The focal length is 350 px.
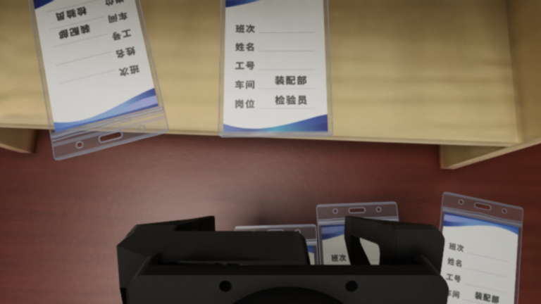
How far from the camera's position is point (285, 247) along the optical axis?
125 millimetres

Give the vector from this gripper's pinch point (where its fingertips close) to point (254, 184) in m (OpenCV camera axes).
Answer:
(-0.020, -0.017, 0.095)

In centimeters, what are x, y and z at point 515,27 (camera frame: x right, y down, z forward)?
(15.6, -7.9, 22.3)

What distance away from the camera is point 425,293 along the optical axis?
11.2 centimetres

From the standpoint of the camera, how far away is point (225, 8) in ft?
0.754

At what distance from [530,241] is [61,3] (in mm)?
408

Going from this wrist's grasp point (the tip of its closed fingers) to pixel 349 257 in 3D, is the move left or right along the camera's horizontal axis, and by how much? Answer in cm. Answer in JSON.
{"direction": "right", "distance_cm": 4.0}

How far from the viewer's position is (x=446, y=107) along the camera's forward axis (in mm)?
220

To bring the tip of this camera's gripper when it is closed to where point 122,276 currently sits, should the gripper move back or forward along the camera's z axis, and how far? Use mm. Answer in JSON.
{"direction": "back", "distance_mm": 86}

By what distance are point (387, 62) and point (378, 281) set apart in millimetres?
157

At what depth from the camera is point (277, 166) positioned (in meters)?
0.315

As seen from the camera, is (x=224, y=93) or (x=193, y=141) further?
(x=193, y=141)

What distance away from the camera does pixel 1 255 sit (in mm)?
298

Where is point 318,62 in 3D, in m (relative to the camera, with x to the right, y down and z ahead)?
(0.030, -0.057, 0.223)

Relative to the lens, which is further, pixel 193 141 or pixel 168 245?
pixel 193 141

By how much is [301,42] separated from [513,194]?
24.0cm

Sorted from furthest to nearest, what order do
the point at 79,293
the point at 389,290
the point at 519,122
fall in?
the point at 79,293
the point at 519,122
the point at 389,290

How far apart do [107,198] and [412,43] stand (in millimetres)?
273

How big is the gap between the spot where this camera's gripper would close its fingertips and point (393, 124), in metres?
0.095

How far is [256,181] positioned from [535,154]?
255 mm

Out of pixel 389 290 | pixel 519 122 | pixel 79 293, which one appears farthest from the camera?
pixel 79 293

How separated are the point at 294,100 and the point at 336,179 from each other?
119 mm

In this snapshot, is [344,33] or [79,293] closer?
[344,33]

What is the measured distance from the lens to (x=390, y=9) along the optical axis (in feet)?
0.761

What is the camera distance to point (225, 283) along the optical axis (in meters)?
0.116

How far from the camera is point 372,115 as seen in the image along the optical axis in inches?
8.61

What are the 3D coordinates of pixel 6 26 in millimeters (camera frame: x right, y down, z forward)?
(-172, -82, 228)
